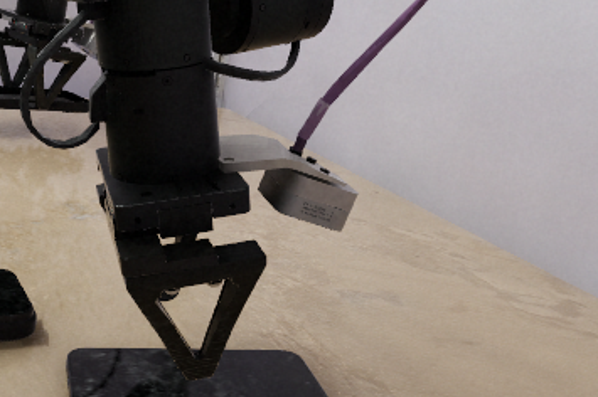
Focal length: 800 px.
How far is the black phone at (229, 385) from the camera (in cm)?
46.7
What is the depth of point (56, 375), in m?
0.457
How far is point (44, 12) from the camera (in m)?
0.927
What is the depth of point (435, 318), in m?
0.636
